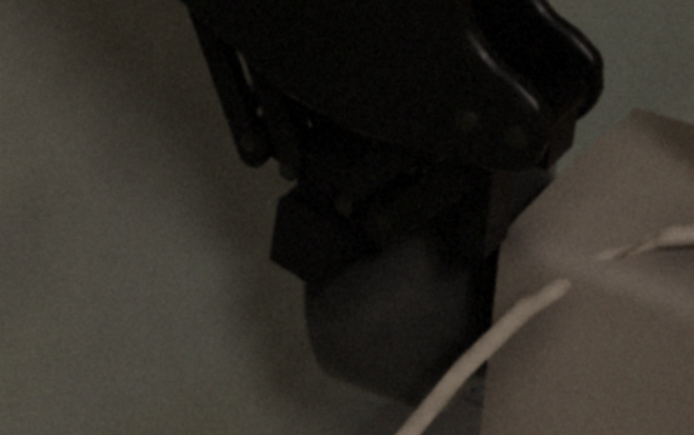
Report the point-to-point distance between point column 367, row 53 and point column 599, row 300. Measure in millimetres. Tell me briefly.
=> The distance is about 68 mm.
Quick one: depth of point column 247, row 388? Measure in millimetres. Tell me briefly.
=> Approximately 442 mm.
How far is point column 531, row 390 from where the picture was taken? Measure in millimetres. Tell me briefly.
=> Estimated at 274 mm.
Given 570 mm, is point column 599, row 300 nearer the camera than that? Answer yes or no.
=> Yes.
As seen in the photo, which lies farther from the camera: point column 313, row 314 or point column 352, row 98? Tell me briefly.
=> point column 313, row 314
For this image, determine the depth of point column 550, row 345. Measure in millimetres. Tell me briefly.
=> 265 mm or so.
